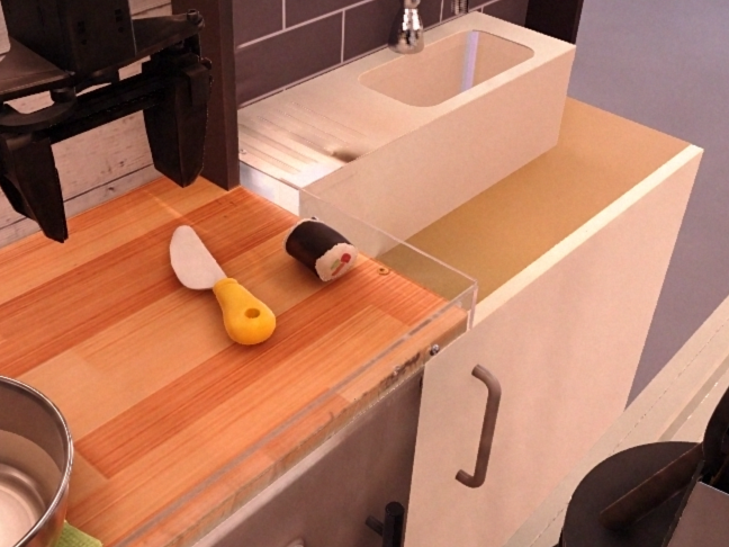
<question>Is the toy knife at (199, 266) farther from the camera than point (669, 316), or is it the other way around?</question>
<answer>point (669, 316)</answer>
<question>What is the depth value of point (483, 453) (cm)? Just the number.</question>
<answer>71.5</answer>
<question>Looking at this photo, is point (557, 347) farther from the camera than point (617, 68)?</question>
<answer>No.</answer>
<question>Say which is nearer to the lens: point (475, 401) or point (645, 526).</question>
<answer>point (645, 526)</answer>
<question>What's the straight distance from point (483, 453) over to the toy knife at (199, 266) (cm)? Just the number.</question>
<answer>29.3</answer>
<question>30cm — is point (415, 457) closer than that to the camera?</question>
<answer>No.</answer>
